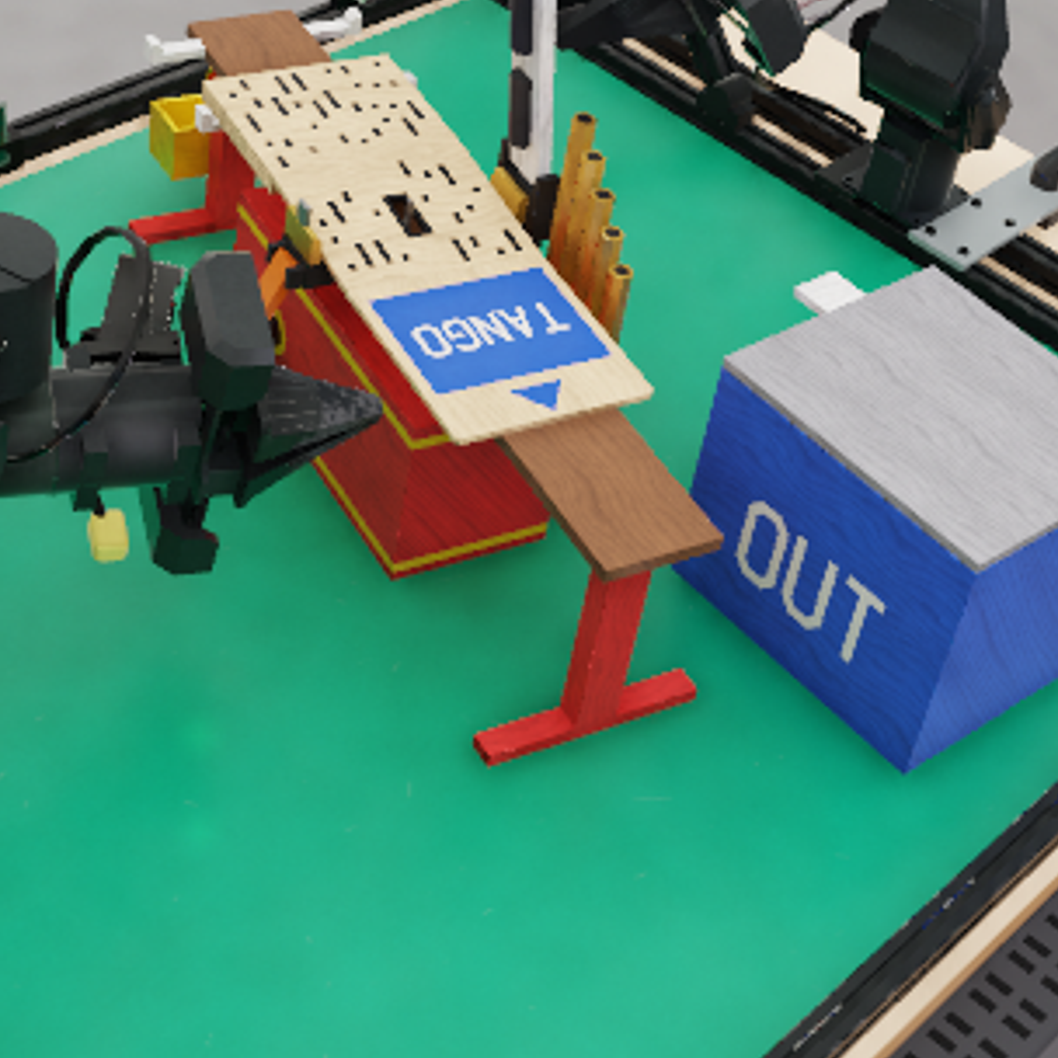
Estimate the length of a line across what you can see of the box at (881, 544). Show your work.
True span: about 21.5 cm
Opposite edges: (788, 671), (1033, 340)
Span in pixels = sqrt((1033 - 788)^2 + (671 - 340)^2) = 412 px
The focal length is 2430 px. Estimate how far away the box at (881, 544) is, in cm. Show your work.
Distance from the camera = focal length * true span / span in pixels = 2430 * 21.5 / 412 = 126.8 cm
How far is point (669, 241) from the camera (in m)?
1.543
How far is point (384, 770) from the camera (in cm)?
115.7
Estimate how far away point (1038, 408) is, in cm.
123.3
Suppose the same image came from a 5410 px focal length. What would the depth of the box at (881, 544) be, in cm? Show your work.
Distance from the camera = focal length * true span / span in pixels = 5410 * 21.5 / 412 = 282.3 cm
